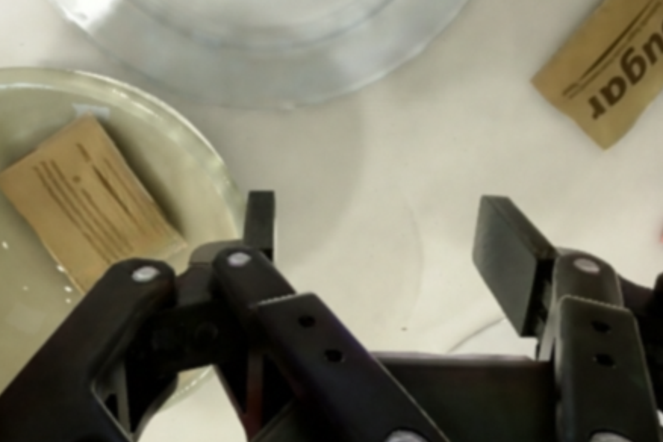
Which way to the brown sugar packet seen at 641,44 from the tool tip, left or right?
right
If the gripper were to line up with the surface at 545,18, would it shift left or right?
right
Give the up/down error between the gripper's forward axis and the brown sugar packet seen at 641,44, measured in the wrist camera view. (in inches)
1.6 up
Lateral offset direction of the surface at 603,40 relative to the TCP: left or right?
right
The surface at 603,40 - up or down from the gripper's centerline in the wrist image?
up
